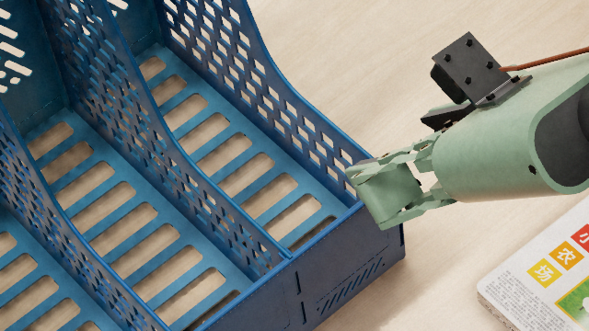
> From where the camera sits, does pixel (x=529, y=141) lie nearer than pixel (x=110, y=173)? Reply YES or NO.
YES.
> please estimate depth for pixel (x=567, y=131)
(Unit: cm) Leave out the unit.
78.9
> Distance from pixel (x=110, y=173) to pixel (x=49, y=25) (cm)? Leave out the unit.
11.6
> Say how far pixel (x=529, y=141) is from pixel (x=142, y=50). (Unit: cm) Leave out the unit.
47.8
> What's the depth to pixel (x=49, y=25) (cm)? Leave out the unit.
109.4
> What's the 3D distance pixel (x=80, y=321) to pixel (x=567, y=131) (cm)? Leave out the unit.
40.6
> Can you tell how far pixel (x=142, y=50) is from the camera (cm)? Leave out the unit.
119.9
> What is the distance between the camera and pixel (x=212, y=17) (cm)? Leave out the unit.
109.3
